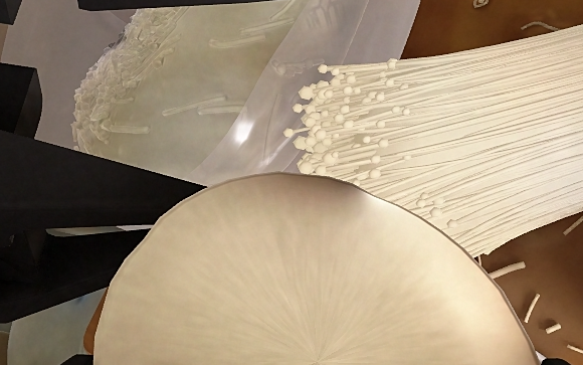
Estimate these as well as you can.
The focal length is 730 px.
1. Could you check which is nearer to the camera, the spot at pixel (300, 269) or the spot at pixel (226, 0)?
It's the spot at pixel (300, 269).
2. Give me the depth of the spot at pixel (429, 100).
Maybe 26.0 centimeters.
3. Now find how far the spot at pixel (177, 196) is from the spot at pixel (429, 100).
Approximately 12.4 centimeters.
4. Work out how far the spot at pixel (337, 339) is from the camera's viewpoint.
It's about 10.9 centimeters away.
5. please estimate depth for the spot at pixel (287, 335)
Depth: 10.9 centimeters.
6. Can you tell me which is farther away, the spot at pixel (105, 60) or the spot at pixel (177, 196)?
Looks like the spot at pixel (105, 60).
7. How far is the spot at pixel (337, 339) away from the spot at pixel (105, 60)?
Approximately 34.2 centimeters.
